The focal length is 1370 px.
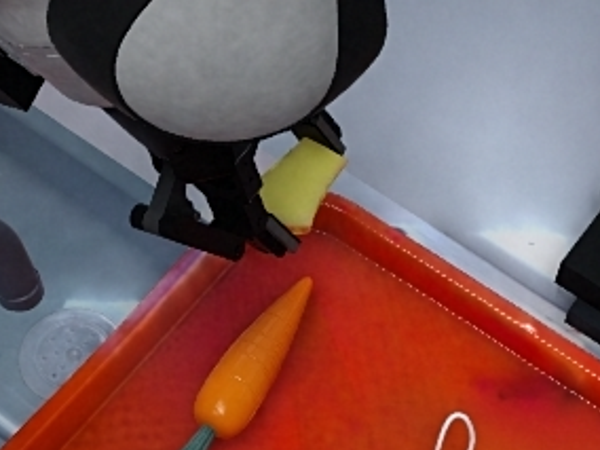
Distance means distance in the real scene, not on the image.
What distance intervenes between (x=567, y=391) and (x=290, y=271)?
0.164 meters

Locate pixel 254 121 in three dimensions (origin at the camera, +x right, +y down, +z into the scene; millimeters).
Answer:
(-13, -31, 413)

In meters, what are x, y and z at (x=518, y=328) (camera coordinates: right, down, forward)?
(0.116, 0.055, 0.720)

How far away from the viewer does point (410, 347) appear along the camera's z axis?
28.72 inches

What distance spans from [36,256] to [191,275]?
0.458 feet

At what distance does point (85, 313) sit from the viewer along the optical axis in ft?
2.673

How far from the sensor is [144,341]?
72.6 cm

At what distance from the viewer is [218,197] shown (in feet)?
2.181

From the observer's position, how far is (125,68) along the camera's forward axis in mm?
396

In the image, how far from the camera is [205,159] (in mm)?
619

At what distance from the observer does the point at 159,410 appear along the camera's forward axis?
0.713 m

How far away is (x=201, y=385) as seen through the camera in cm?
72.0

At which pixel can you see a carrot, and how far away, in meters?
(233, 377), 0.690 meters
